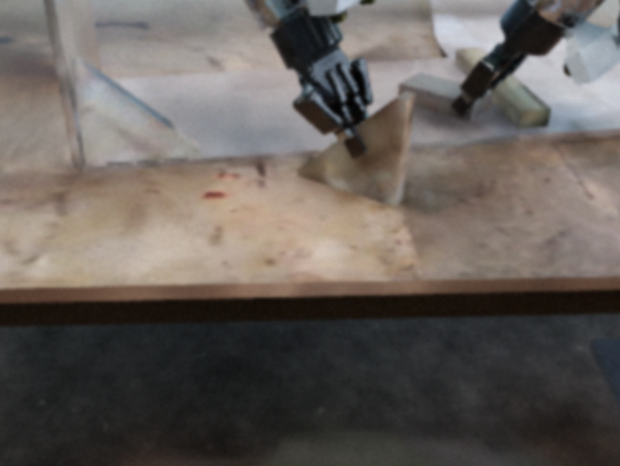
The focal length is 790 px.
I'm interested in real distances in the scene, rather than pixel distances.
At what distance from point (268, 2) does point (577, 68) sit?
0.366m

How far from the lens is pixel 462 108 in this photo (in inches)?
42.98

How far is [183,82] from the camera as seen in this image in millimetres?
1244

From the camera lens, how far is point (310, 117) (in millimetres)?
911

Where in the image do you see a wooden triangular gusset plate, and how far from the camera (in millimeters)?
(383, 167), 948 millimeters

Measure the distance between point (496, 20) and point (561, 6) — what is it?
21.59 inches

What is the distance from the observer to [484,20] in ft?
4.851

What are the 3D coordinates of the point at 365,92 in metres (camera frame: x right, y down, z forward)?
(0.065, -0.170, 0.967)

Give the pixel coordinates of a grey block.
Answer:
(442, 92)

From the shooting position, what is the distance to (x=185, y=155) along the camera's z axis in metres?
1.032

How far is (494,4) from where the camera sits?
1551 mm

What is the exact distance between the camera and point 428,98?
1.123m

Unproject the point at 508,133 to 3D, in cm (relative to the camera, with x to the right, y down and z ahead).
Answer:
(26.8, -13.5, 110.8)

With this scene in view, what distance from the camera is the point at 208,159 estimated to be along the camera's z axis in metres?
1.043
